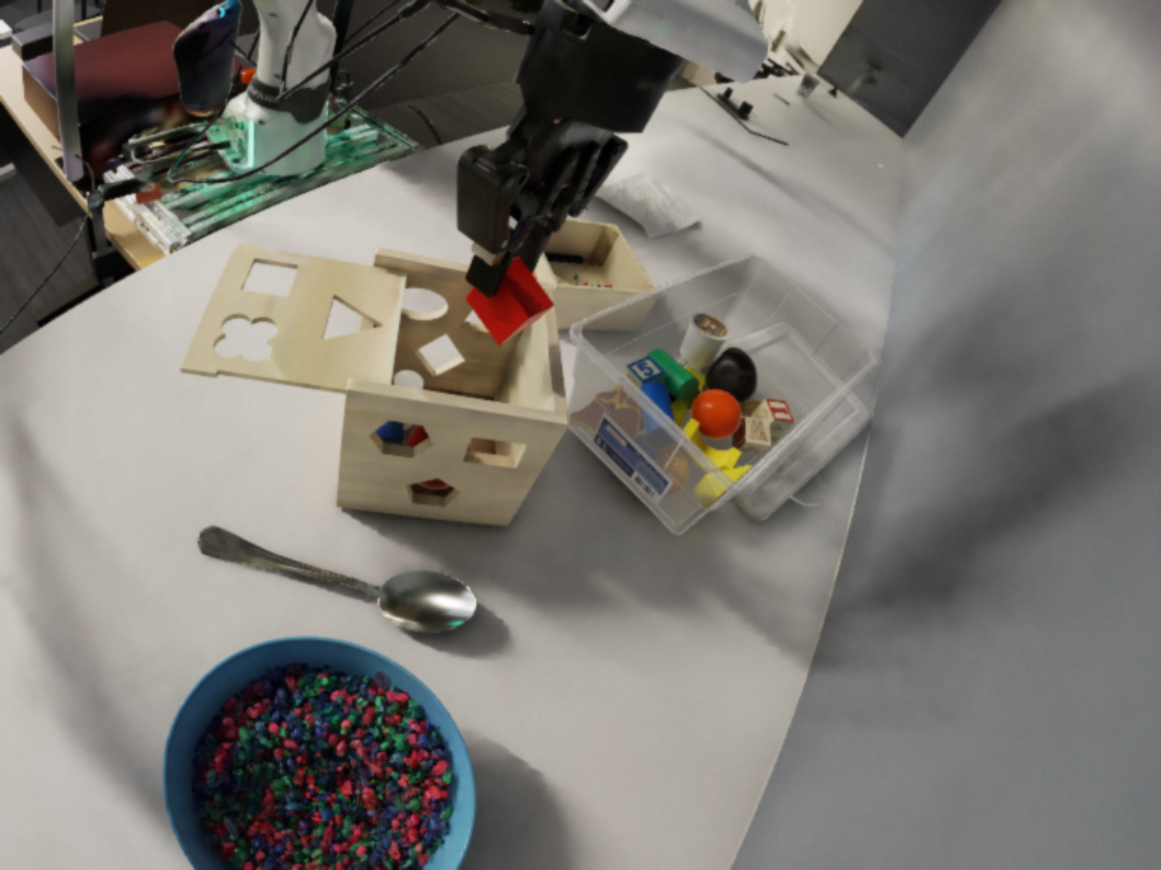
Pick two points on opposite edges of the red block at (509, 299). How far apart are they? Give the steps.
Real span ~ 4.4 cm
Endpoints: (481, 321), (537, 280)
Span in the image = sqrt((537 - 481)**2 + (321 - 280)**2) = 69 px
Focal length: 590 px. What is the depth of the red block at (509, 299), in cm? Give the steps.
Distance from the camera = focal length * real span / span in the image = 590 * 4.4 / 69 = 37.6 cm
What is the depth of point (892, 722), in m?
0.337
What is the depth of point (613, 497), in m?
0.537
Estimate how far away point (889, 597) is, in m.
0.457
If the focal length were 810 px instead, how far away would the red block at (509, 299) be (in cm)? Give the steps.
Distance from the camera = focal length * real span / span in the image = 810 * 4.4 / 69 = 51.7 cm
